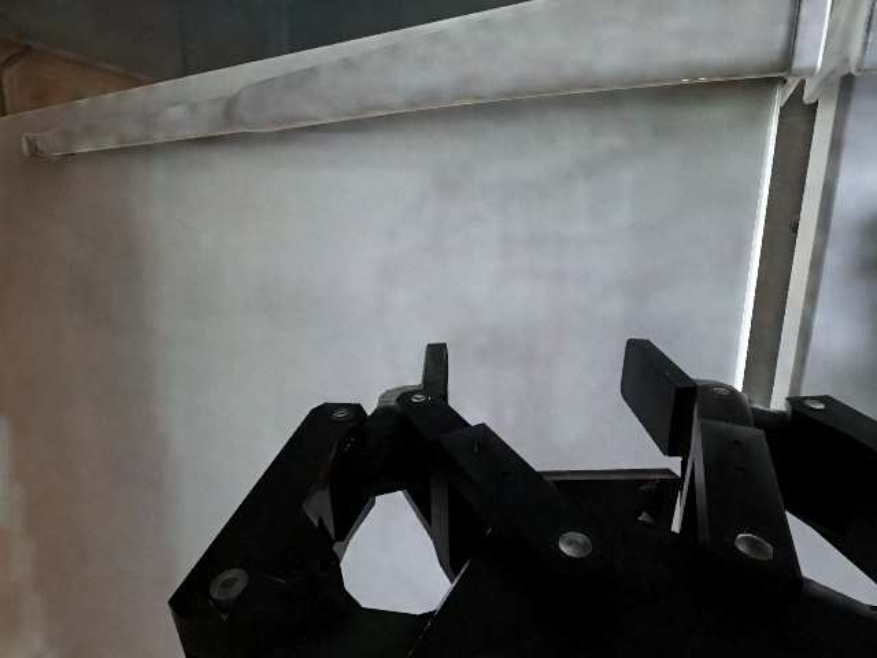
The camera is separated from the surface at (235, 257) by 0.310 m.
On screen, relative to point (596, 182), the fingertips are lower.
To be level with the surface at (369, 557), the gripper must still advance 0.075 m.
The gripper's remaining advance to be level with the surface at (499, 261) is 0.071 m.
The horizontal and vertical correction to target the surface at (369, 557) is 0.076 m left and 0.170 m down.
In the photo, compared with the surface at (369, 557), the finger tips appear higher.
